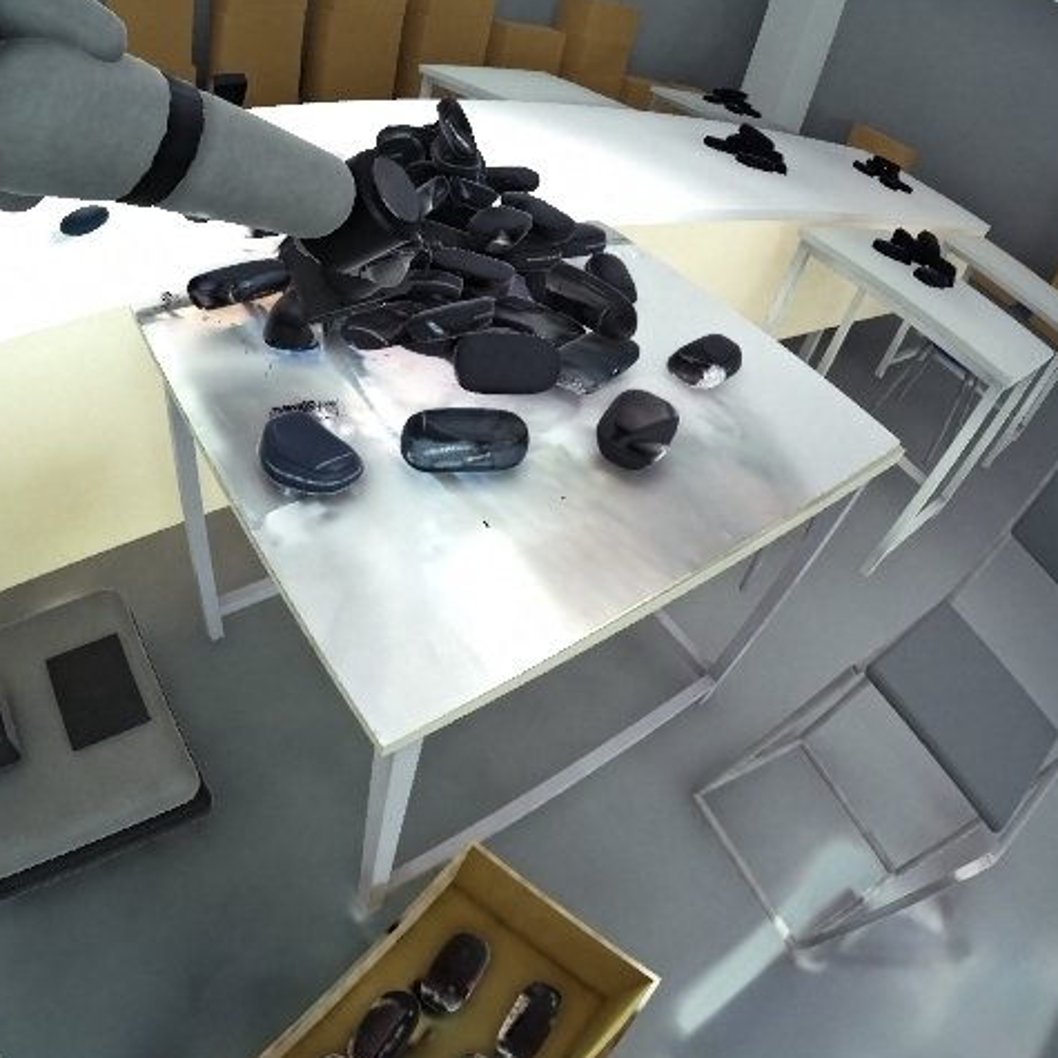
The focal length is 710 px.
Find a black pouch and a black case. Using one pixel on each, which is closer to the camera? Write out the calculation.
Black pouch: at (504, 355), depth ≈ 83.7 cm
Black case: at (468, 433), depth ≈ 74.1 cm
Comparison: 74.1 < 83.7
Closer: black case
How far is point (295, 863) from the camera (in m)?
1.17
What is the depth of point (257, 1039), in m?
0.94
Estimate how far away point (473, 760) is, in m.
1.37
